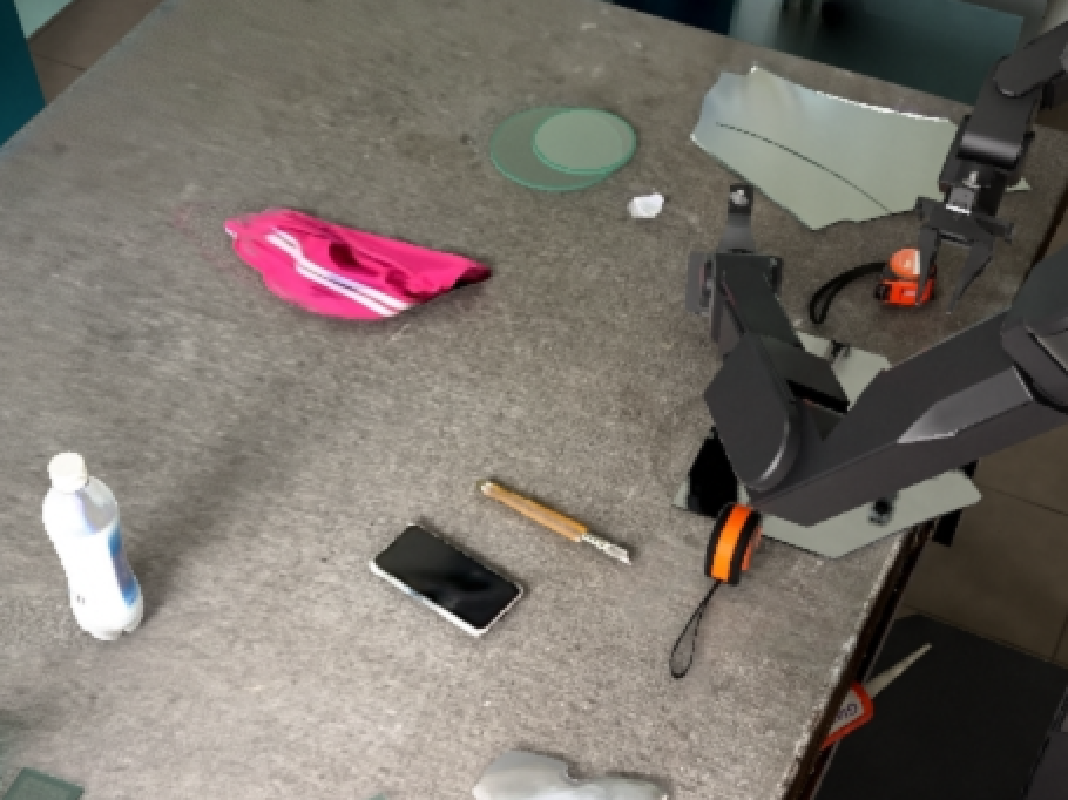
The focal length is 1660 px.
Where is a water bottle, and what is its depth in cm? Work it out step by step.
Position in the image: (102, 573)
Opposite edges: (64, 567), (123, 547)
Size in the image = sqrt((123 - 64)^2 + (567 - 547)^2) = 62 px
Actual size: about 5.6 cm
Depth = focal length * actual size / size in the image = 1660 * 5.6 / 62 = 149.9 cm
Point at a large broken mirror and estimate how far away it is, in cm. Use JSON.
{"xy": [886, 151], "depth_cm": 208.4}
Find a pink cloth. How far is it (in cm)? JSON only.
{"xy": [299, 268], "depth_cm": 192.1}
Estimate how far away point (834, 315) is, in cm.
189.6
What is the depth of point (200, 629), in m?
1.610
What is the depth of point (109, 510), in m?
1.481
